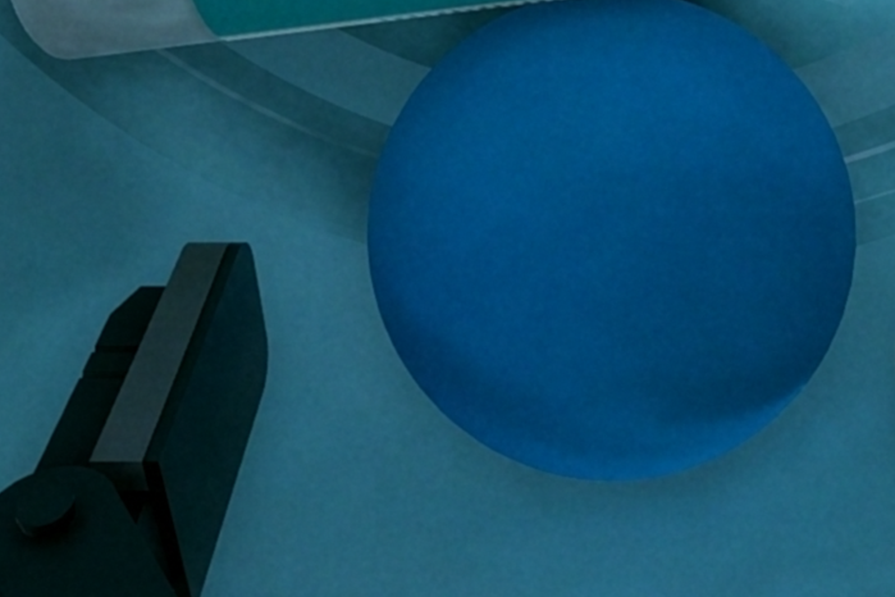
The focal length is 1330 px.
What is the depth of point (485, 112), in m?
0.150
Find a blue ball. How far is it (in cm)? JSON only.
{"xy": [628, 142], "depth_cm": 14.4}
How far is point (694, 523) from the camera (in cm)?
17.9
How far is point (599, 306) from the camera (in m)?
0.142
